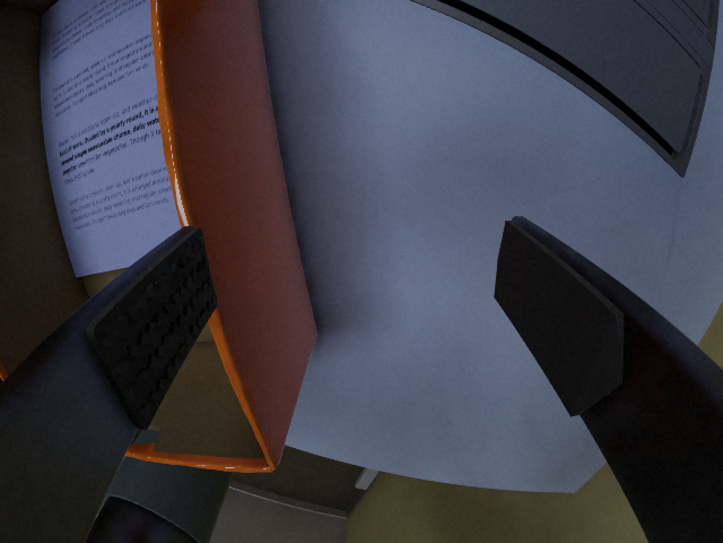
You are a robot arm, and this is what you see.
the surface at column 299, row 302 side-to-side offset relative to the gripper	left: 4.0 centimeters
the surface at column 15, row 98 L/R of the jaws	left
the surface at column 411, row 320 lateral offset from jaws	right: 4.9 centimeters
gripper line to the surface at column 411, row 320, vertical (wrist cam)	down: 12.4 centimeters
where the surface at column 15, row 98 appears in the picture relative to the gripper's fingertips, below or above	above
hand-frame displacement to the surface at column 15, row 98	left: 31.4 centimeters, up: 10.9 centimeters, forward: 14.4 centimeters
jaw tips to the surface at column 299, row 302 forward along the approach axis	12.8 centimeters
